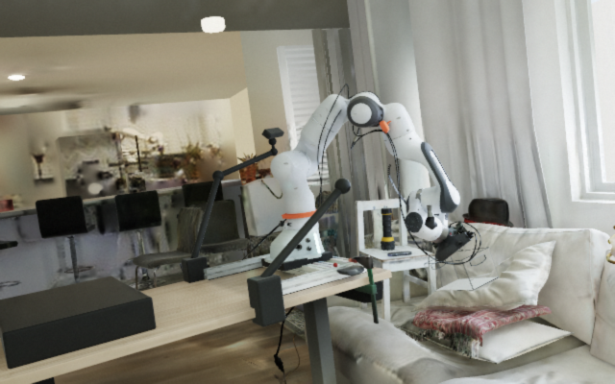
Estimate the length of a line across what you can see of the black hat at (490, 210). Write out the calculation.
Physical size ≈ 19.1 cm
Edges: (468, 207), (509, 213)
Size in the image = sqrt((509 - 468)^2 + (213 - 207)^2) = 41 px
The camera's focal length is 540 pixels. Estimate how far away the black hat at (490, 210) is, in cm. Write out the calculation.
Distance from the camera = focal length * physical size / size in the image = 540 * 19.1 / 41 = 251.6 cm
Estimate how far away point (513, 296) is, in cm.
185.1
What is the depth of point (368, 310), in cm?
263.5
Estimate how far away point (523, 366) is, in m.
1.867
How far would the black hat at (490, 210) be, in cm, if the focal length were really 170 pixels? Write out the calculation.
Distance from the camera = focal length * physical size / size in the image = 170 * 19.1 / 41 = 79.2 cm
